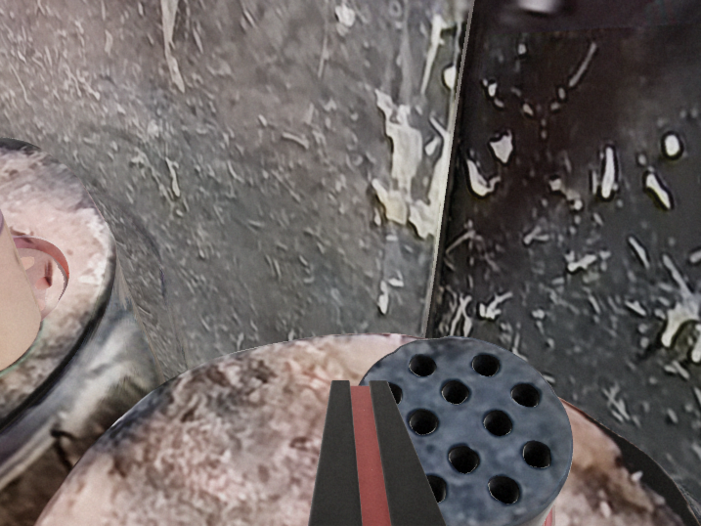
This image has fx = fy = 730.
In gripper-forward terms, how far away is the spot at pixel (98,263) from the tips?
36.2 cm
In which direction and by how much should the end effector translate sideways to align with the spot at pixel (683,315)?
right 21.0 cm
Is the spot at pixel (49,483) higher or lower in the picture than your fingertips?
lower
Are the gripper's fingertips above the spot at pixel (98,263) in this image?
no
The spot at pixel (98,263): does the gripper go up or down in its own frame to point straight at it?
down
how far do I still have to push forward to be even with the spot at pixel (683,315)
26.1 cm
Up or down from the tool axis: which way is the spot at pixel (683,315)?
down
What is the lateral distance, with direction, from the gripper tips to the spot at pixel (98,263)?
left 17.7 cm
